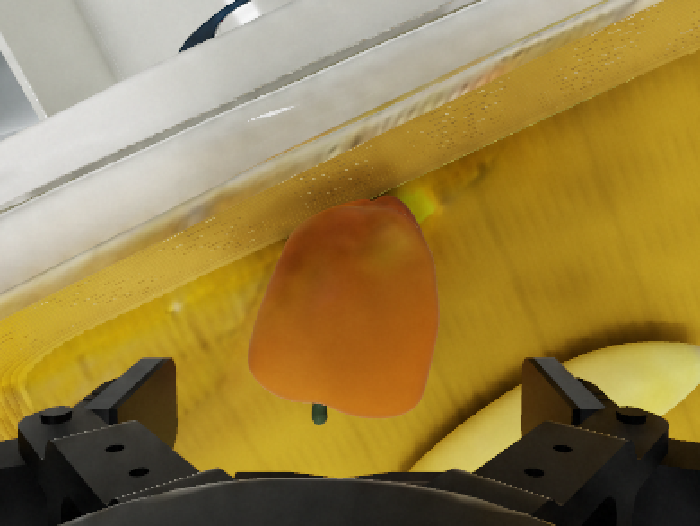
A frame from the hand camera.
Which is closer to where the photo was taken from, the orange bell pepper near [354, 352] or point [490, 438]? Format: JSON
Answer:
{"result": "orange bell pepper near [354, 352]"}
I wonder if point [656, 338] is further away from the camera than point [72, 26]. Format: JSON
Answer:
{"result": false}
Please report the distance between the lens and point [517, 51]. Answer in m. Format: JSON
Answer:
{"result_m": 0.184}
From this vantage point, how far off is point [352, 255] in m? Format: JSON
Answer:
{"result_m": 0.212}
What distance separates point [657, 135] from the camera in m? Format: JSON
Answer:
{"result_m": 0.252}
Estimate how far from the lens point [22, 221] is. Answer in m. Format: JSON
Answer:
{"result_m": 0.277}
